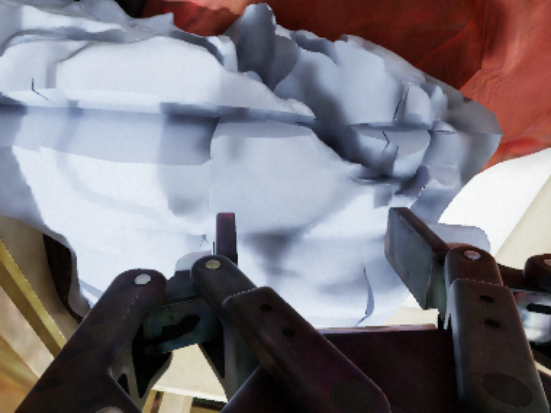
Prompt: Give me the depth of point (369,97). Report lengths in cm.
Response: Roughly 17 centimetres from the viewpoint.

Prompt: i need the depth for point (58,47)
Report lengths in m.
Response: About 0.15 metres.

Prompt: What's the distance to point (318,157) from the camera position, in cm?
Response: About 18 centimetres from the camera.

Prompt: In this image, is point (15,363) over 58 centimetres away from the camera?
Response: nope

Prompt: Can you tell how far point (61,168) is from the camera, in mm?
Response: About 166 millimetres from the camera.

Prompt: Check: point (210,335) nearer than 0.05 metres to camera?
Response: nope

